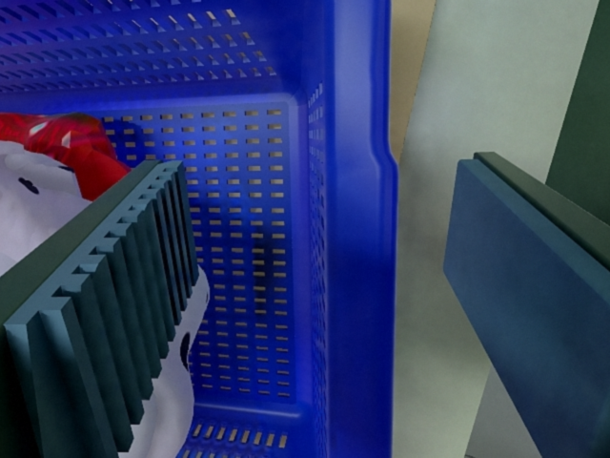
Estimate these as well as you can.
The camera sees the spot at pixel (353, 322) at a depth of 13.1 cm.
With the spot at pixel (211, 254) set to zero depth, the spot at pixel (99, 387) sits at -20.1 cm.
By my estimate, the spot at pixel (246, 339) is 25.5 cm from the camera.
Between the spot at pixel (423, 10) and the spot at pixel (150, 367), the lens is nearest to the spot at pixel (150, 367).
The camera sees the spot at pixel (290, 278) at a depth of 24.3 cm.
